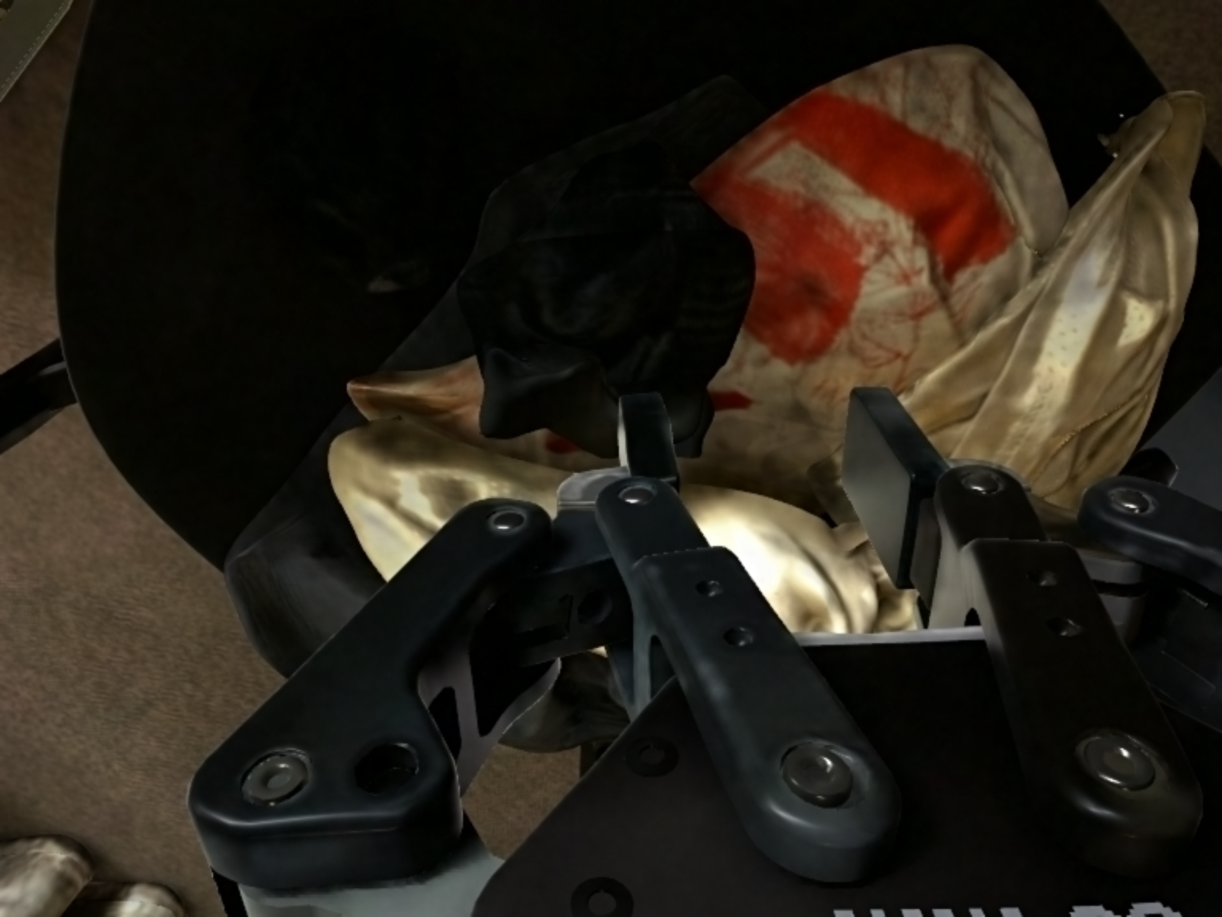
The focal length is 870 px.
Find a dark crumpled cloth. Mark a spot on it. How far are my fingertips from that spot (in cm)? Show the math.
Where the fingertips would meet: pixel (748, 436), depth ≈ 17.1 cm
Dark crumpled cloth: pixel (586, 273), depth ≈ 23.3 cm
Ahead = object depth − fingertip depth = 23.3 − 17.1 = 6.2 cm
Right of the fingertips ≈ -3.4 cm
Down from the fingertips ≈ -4.5 cm
Straight-line distance = √(ahead² + right² + down²) = √(6.2² + (-3.4)² + (-4.5)²) = 8.4 cm
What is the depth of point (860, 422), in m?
0.159
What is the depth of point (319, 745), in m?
0.082
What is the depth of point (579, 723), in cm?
38.5
